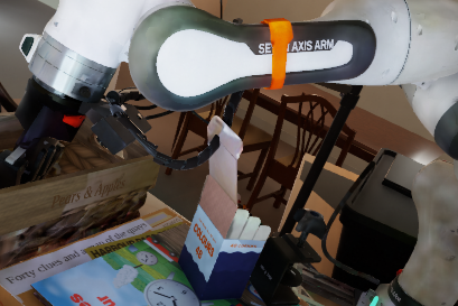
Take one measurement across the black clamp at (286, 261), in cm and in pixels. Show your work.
Actual span ≈ 12.4 cm
Opposite edges: (265, 304), (313, 210)
Span in the image = sqrt((313 - 265)^2 + (304 - 210)^2) = 106 px
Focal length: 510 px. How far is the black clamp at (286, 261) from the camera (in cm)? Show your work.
Distance from the camera = focal length * actual span / span in the image = 510 * 12.4 / 106 = 59.7 cm
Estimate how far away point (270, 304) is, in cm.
60.2
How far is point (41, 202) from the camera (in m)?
0.560
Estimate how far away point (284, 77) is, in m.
0.508
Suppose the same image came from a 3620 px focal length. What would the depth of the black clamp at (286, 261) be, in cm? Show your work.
Distance from the camera = focal length * actual span / span in the image = 3620 * 12.4 / 106 = 423.5 cm
